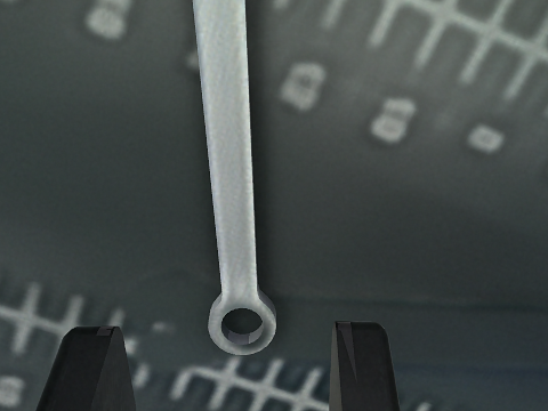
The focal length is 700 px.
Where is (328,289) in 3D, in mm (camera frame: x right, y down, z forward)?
(13, 20, 163)

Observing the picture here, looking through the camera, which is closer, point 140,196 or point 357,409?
point 357,409

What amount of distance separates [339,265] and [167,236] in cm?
4.0

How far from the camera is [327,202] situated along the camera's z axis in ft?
0.50

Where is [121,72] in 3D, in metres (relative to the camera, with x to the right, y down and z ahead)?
(-0.031, -0.027, 0.141)

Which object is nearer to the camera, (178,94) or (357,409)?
(357,409)

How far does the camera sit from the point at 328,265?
16.0 centimetres

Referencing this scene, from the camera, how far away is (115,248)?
159 mm

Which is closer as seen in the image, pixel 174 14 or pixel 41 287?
pixel 174 14

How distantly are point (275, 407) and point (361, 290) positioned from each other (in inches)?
1.60

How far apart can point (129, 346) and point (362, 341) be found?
0.325 ft

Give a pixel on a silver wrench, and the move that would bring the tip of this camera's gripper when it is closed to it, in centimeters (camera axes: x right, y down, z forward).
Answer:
[226,80], offset (-0.3, -4.8, 4.0)

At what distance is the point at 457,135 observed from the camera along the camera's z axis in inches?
5.73

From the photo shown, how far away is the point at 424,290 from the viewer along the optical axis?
0.16 metres

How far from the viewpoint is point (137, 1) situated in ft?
0.44

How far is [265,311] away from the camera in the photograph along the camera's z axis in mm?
160

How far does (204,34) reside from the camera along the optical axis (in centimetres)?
13.3
